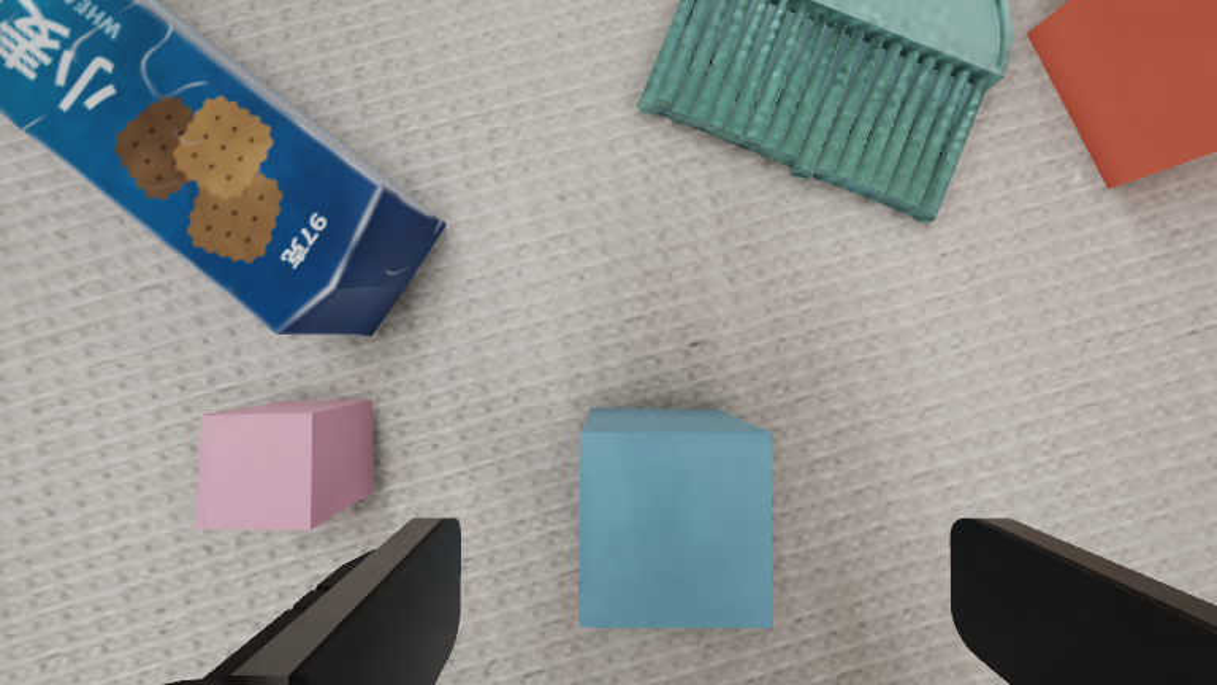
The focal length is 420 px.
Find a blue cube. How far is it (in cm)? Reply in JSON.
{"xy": [666, 536], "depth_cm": 10.9}
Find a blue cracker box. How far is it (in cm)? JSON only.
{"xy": [281, 229], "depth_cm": 12.1}
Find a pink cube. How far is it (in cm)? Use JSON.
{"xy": [257, 451], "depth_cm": 12.7}
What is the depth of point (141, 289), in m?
0.16
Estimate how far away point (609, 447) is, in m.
0.11
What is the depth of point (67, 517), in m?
0.16
